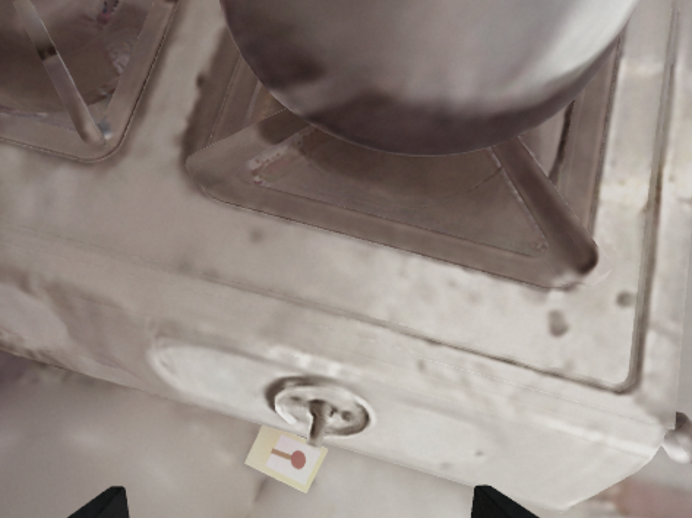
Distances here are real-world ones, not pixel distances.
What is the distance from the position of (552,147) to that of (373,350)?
0.610 ft

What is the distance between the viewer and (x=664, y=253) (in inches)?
10.20

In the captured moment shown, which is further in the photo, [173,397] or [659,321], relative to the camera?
[173,397]

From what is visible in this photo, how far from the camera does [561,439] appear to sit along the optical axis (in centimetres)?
24.0

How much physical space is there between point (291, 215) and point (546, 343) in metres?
0.132

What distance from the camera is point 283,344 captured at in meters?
0.227

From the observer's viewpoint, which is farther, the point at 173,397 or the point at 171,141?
the point at 173,397

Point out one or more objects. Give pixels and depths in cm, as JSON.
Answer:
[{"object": "gas hose", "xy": [686, 438], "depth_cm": 24.5}]

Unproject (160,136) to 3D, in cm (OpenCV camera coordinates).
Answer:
(-9.6, -6.2, 24.3)

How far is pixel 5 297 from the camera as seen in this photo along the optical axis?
230 millimetres

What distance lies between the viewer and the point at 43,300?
0.227 metres

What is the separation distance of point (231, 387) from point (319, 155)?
0.458 ft

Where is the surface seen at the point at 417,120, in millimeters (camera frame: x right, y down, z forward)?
(25, -50, 186)

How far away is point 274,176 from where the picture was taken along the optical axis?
0.979 feet

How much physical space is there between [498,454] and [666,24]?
0.814 ft

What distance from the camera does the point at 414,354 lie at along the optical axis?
0.752 feet

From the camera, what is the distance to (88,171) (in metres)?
0.234

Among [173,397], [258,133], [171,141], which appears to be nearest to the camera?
[258,133]
